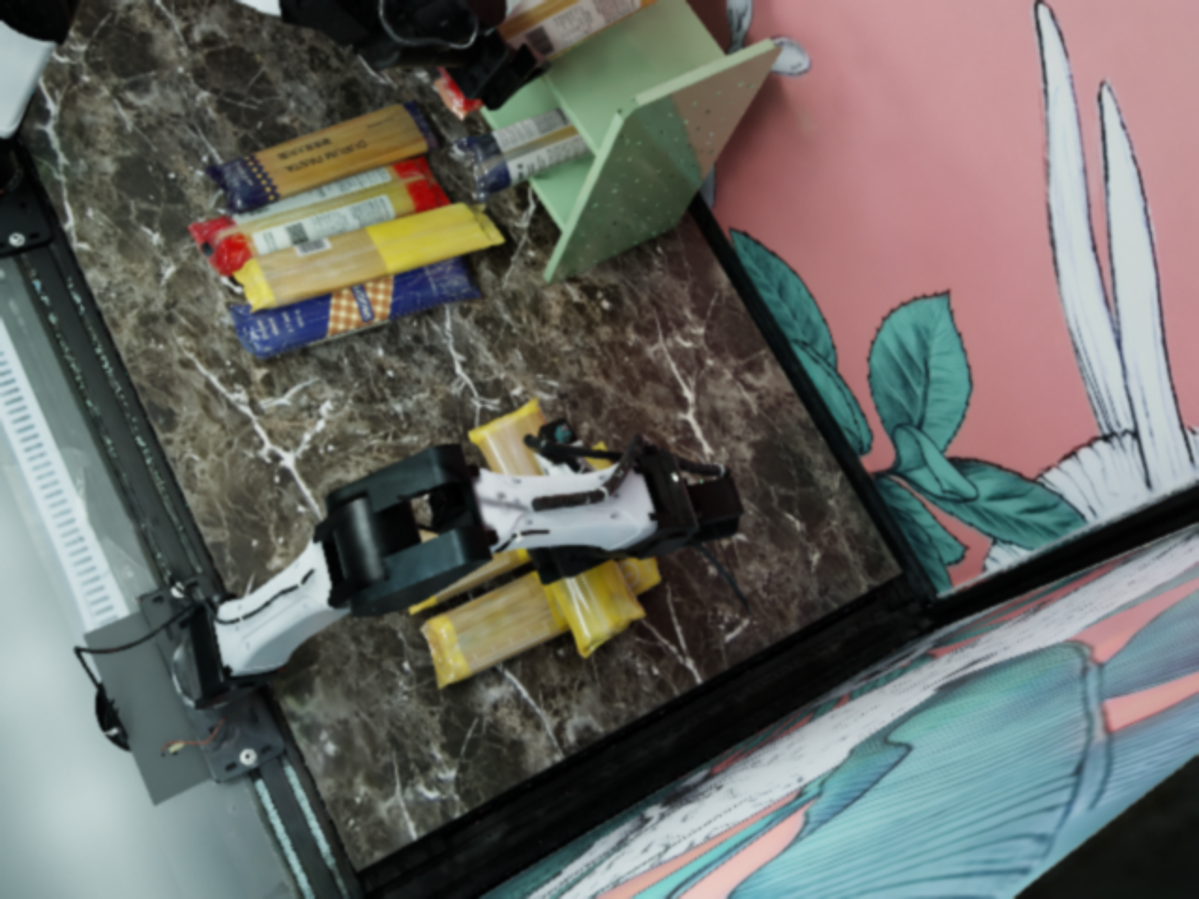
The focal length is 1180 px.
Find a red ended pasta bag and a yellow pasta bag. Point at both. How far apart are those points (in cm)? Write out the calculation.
Red ended pasta bag: pixel (325, 220), depth ≈ 133.9 cm
Yellow pasta bag: pixel (448, 225), depth ≈ 136.3 cm
Offset across the image ≈ 13.7 cm
Depth offset = 136.3 - 133.9 = 2.4 cm
Straight-line distance = sqrt(offset across the image^2 + depth offset^2) = sqrt(13.7^2 + 2.4^2) = 13.9 cm
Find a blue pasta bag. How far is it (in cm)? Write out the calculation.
Position in the image: (396, 293)
Edge pixels: (238, 334), (473, 282)
Size in the image = sqrt((473 - 238)^2 + (334 - 282)^2) = 241 px
Real size ≈ 26.7 cm
Depth = focal length * real size / size in the image = 1180 * 26.7 / 241 = 130.7 cm
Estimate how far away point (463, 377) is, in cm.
134.7
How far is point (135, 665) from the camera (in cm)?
114.8
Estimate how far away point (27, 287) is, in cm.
125.8
